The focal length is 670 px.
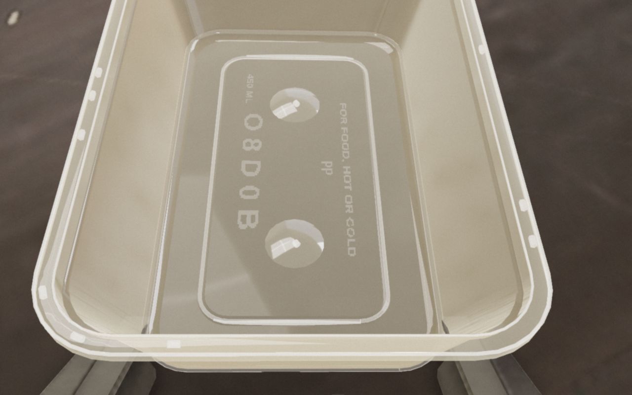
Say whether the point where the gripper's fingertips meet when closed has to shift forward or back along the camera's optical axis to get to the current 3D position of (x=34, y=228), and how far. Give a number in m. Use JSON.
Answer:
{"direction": "forward", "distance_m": 0.029}

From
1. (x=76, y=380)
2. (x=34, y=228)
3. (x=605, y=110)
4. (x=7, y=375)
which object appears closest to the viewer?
(x=76, y=380)

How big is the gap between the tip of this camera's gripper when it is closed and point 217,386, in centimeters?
3.5

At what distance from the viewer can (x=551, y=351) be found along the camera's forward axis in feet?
0.722

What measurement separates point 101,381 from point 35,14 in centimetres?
18.0

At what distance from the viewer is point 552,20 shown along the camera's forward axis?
0.276 metres

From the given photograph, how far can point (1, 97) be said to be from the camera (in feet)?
0.841

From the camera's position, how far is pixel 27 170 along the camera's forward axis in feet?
0.800

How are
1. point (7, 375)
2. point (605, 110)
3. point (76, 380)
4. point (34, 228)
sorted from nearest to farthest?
point (76, 380)
point (7, 375)
point (34, 228)
point (605, 110)

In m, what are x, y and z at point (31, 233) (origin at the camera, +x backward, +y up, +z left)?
(-0.234, -0.013, 0.100)

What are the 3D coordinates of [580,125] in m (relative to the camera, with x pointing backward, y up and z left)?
(-0.255, 0.028, -0.102)

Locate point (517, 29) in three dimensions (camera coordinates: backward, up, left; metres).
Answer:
(-0.273, 0.069, -0.083)

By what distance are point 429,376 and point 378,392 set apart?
17 mm

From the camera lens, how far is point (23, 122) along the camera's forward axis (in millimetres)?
252

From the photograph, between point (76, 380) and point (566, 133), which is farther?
point (566, 133)

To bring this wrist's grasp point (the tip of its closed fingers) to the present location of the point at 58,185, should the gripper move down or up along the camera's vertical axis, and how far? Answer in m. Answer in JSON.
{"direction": "up", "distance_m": 0.043}

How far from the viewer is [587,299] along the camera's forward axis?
0.747 ft

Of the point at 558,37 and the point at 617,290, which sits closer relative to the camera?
the point at 617,290

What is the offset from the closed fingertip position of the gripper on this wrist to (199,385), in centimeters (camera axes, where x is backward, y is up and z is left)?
(-0.8, -2.2, 3.2)

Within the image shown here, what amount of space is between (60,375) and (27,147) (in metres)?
0.121

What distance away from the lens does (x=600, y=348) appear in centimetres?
22.1

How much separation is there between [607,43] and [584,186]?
2.67 inches

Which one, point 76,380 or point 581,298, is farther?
point 581,298

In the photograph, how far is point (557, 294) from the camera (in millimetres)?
228

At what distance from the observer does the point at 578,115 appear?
0.257 metres

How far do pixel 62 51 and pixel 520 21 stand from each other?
0.612ft
